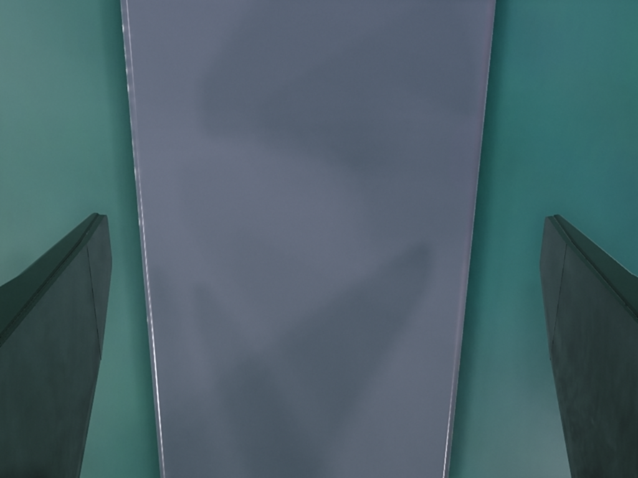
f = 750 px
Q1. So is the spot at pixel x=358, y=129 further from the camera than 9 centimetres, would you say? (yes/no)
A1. yes

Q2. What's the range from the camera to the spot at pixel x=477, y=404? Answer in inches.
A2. 8.1 inches

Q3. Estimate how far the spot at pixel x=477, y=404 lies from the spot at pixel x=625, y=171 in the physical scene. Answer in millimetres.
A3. 73 millimetres

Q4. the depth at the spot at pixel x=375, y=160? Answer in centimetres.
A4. 16.8 centimetres

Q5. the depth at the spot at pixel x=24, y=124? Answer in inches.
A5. 6.9 inches

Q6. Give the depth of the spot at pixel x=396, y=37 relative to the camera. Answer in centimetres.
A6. 15.7 centimetres

